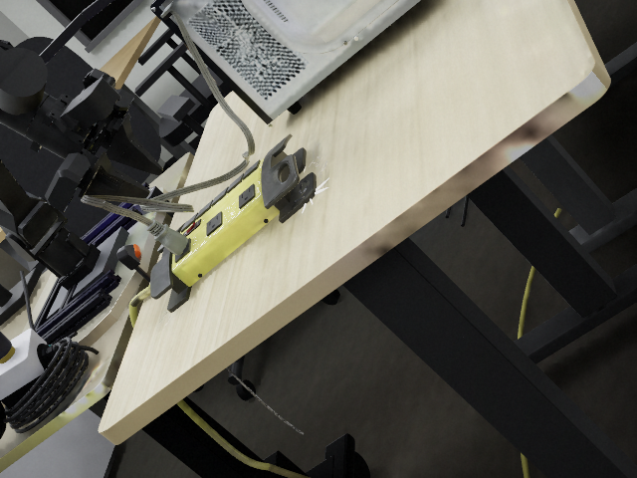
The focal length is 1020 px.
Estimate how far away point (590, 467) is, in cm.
130.6
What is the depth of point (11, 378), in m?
1.378
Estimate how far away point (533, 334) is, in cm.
199.6
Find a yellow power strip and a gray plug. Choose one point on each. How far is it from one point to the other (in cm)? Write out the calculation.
Yellow power strip: pixel (260, 206), depth: about 122.5 cm
Gray plug: pixel (179, 241), depth: about 126.9 cm
Gap in the image plane: about 11.1 cm
Depth gap = 126.9 - 122.5 = 4.4 cm
Distance = sqrt(gap in the image plane^2 + depth gap^2) = sqrt(11.1^2 + 4.4^2) = 11.9 cm
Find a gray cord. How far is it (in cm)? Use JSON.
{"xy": [160, 204], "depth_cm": 128.6}
